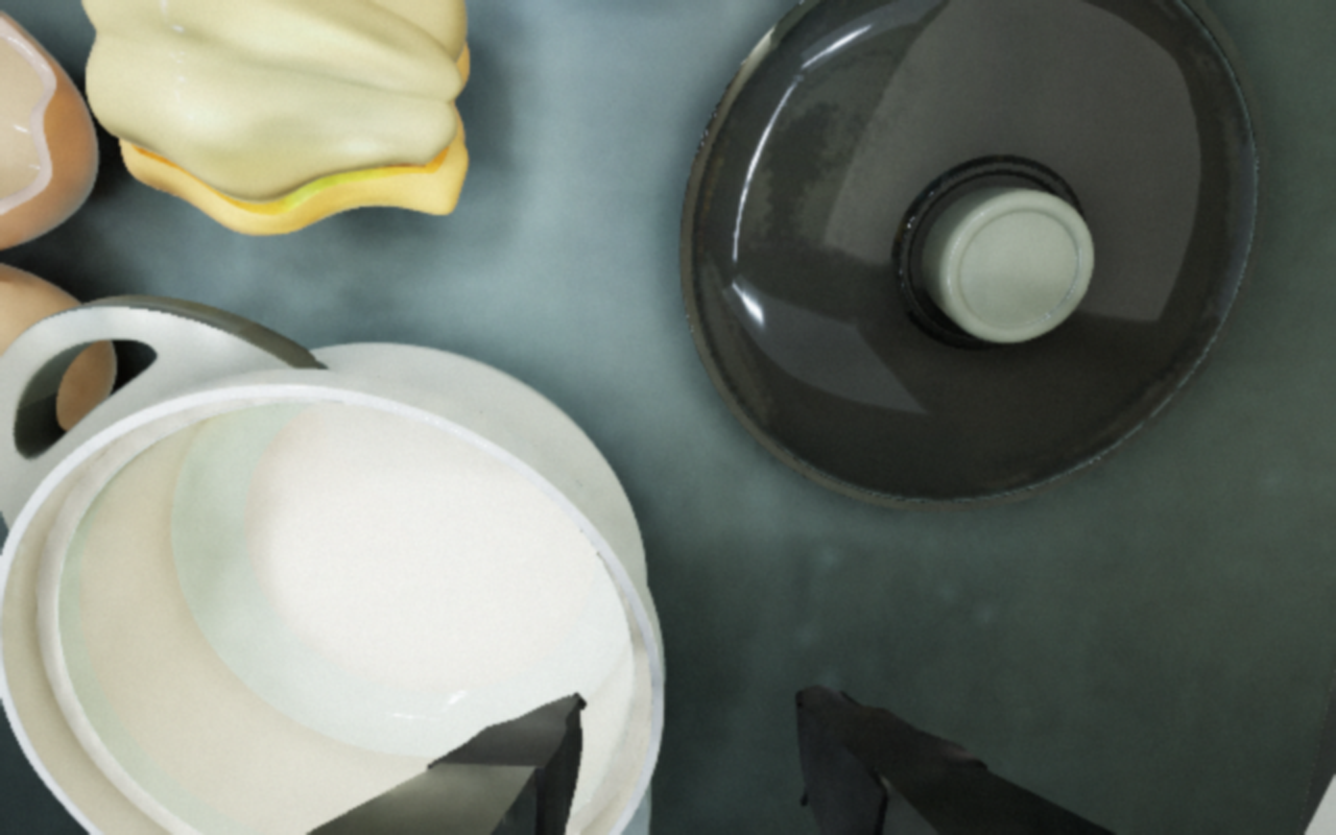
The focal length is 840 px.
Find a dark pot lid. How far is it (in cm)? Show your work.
Location: (842, 284)
Endpoints: (678, 255), (1258, 255)
Apparent size = 1258 - 678 = 580 px
Real size ≈ 11.1 cm
Depth = focal length · real size / apparent size = 840 · 11.1 / 580 = 16.1 cm
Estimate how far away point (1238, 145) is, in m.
0.153
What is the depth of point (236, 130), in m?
0.122
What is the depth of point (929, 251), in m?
0.151
